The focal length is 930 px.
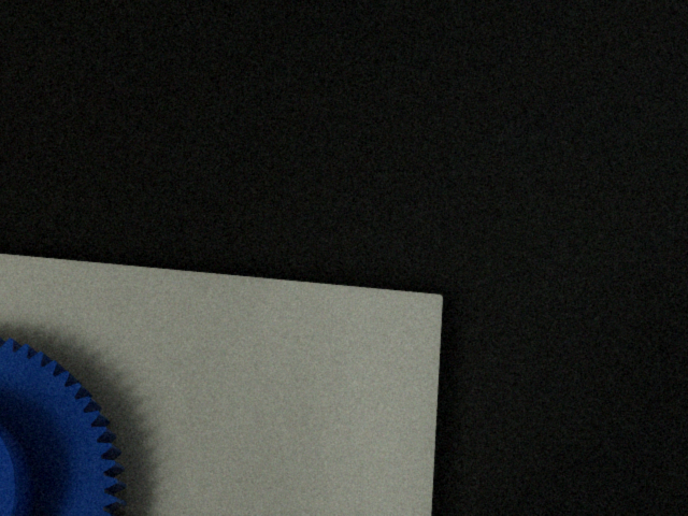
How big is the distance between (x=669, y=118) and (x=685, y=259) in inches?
1.30

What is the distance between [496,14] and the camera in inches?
8.59

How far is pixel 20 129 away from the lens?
0.674ft

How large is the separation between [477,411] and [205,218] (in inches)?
2.77

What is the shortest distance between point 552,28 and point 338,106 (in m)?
0.054

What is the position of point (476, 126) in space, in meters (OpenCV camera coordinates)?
(0.030, -0.030, 0.210)

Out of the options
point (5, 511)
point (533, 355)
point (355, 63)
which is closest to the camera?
point (5, 511)

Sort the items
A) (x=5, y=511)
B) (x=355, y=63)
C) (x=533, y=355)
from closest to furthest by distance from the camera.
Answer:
(x=5, y=511)
(x=533, y=355)
(x=355, y=63)

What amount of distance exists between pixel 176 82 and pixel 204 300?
0.055 metres

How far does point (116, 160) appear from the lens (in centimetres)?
20.4

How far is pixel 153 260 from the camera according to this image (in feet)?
0.646

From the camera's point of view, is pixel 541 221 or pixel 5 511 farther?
pixel 541 221

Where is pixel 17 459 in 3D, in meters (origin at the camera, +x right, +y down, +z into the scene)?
(-0.056, 0.035, 0.158)

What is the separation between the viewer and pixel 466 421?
0.618 feet

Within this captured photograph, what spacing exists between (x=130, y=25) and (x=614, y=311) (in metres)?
0.125

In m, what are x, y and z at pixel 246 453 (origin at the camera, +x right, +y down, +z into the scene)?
(-0.019, 0.037, 0.178)

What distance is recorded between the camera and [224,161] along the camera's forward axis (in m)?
0.205

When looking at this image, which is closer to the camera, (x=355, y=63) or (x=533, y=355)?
(x=533, y=355)

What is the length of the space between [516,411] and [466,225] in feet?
0.135

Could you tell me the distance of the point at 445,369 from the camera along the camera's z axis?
19.2 centimetres

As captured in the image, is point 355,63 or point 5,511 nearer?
point 5,511

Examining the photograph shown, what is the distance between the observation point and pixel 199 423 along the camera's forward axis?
0.179m

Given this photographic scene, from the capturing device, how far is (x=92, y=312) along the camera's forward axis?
0.186 meters
